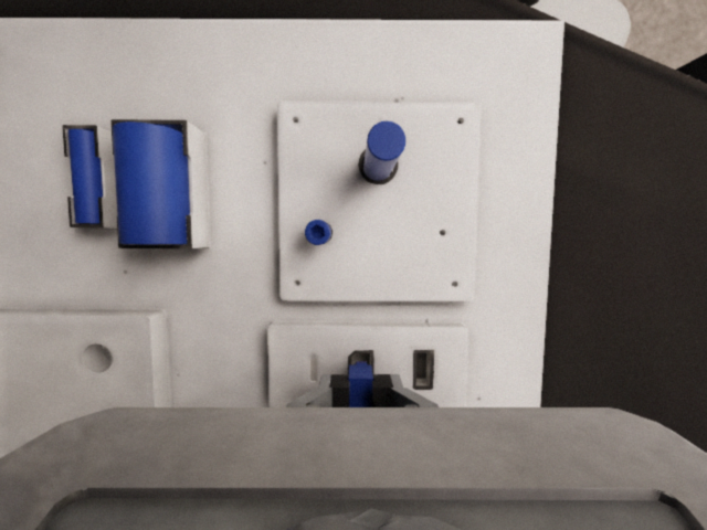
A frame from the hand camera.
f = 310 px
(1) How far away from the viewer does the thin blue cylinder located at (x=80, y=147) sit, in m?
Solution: 0.163 metres
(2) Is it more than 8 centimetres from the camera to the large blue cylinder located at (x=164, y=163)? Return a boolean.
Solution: true
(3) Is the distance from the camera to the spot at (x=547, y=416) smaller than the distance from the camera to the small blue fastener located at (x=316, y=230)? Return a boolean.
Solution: true
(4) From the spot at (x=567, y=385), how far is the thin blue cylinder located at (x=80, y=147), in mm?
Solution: 316 millimetres
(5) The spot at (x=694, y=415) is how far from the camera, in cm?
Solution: 19.8 centimetres
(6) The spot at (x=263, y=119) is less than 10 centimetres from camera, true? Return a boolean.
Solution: false
